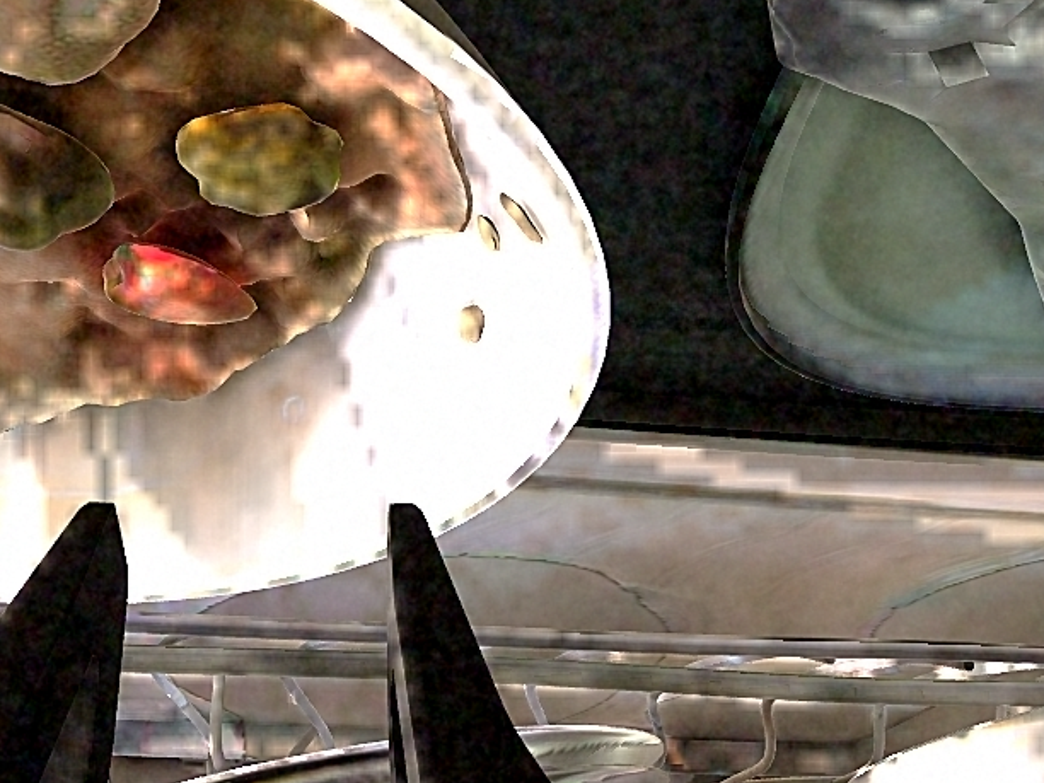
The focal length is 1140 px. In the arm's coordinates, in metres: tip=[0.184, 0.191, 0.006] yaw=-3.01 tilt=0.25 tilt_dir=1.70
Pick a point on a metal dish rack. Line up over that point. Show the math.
Metal dish rack: pixel (1019, 693)
Spot straight below the gripper: (273, 213)
Gap right in the image ~ 0.152 m
Gap up in the image ~ -0.132 m
Image right, in the arm's axes = (cos(yaw), sin(yaw)) = (cos(-3.01), sin(-3.01)) = (-0.991, -0.131)
Image up, in the arm's axes = (-sin(yaw), cos(yaw)) = (0.131, -0.991)
Move = gap right * image right + gap up * image up = 0.152 * (-0.991, -0.131) + (-0.132) * (0.131, -0.991) = (-0.168, 0.111) m
Target = tip + move = (0.184, 0.191) + (-0.168, 0.111) = (0.016, 0.302) m
Length of the move = sqrt((-0.168)**2 + 0.111**2) = 0.201 m
Lined up before moving (within 0.02 m)? 0.201 >= 0.02, so no
